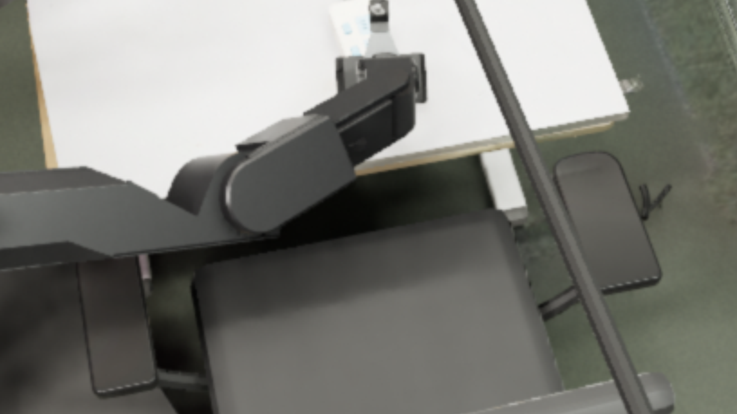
- What's nearer the camera in this picture, the point at (x=391, y=201) or the point at (x=457, y=152)?
- the point at (x=457, y=152)
- What's nearer the camera in this picture, the point at (x=636, y=250) or the point at (x=394, y=80)?
- the point at (x=394, y=80)
- What's nearer the camera in this picture, the point at (x=466, y=362) or the point at (x=87, y=237)?
- the point at (x=87, y=237)
- Depth to the point at (x=459, y=176), please.
- 7.7ft
